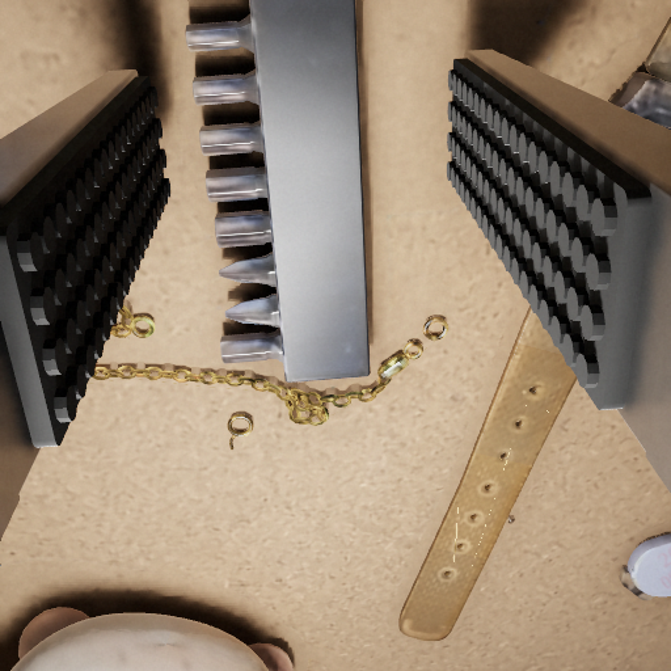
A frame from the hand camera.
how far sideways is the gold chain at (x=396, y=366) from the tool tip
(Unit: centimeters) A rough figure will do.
right 2
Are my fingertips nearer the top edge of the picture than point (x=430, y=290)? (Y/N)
Y.
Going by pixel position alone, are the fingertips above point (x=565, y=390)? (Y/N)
Y.
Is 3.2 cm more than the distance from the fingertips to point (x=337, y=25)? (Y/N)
Y.
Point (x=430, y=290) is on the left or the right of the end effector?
right
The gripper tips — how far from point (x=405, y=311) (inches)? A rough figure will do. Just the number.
2
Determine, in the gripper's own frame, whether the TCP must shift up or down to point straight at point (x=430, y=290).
down
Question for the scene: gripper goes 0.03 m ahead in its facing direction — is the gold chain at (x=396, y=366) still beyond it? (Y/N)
N.
